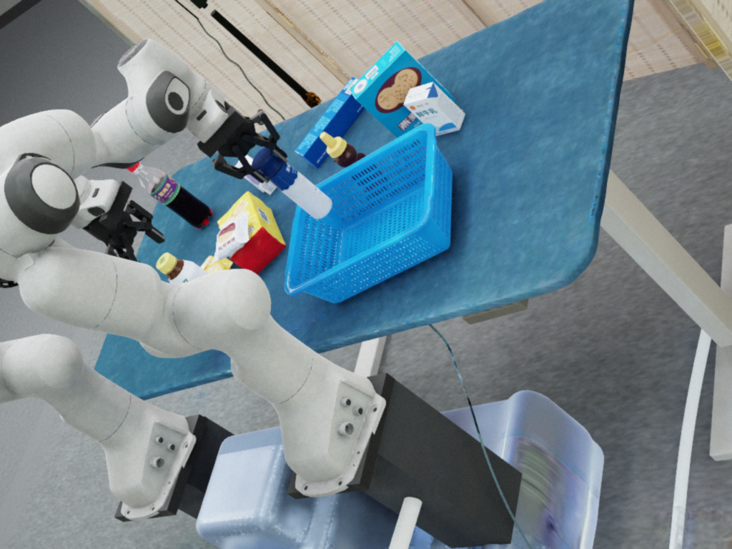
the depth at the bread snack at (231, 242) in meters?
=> 2.34 meters
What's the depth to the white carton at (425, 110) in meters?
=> 2.17 meters
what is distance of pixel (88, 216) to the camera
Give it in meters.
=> 2.11 meters
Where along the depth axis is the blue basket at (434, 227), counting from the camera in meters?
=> 1.96 meters
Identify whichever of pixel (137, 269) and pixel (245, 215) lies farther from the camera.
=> pixel (245, 215)
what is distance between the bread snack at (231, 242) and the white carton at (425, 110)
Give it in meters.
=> 0.50 meters
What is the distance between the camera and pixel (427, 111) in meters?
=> 2.17 meters
